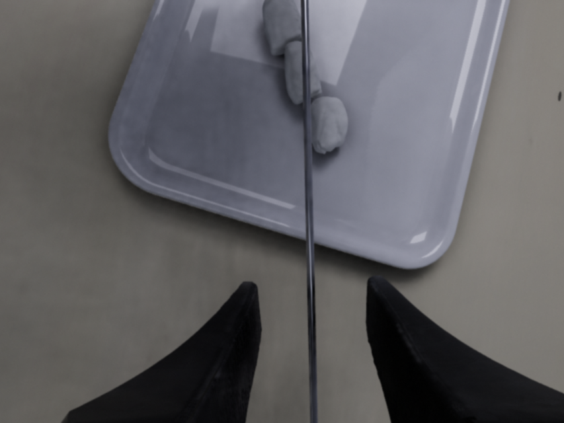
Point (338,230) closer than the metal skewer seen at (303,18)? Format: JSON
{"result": false}

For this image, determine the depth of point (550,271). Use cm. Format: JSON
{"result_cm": 20.2}

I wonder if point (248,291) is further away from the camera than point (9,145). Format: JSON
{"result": false}

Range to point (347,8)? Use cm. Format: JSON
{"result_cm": 18.5}

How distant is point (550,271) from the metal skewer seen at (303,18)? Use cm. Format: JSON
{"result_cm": 22.2}

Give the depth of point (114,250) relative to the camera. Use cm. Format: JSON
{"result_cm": 16.7}

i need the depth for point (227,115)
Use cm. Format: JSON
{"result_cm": 17.3}

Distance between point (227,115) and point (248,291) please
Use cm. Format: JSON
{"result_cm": 10.3}

